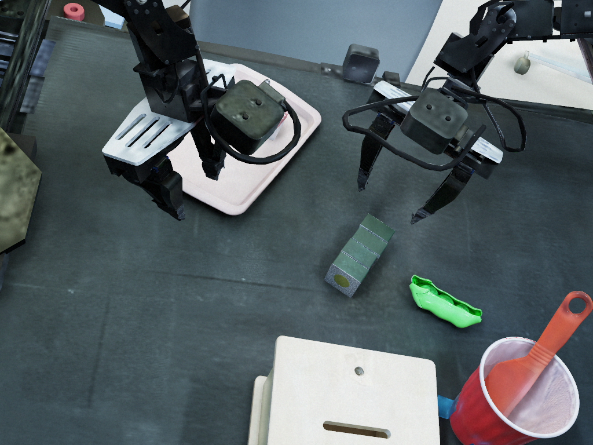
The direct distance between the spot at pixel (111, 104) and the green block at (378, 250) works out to 38 cm.
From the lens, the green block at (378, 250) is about 76 cm away.
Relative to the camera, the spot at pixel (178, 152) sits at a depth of 82 cm.
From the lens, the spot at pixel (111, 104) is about 84 cm away.
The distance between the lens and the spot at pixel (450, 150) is 69 cm.
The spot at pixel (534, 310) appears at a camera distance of 82 cm.
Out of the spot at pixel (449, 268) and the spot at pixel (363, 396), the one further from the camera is the spot at pixel (449, 268).
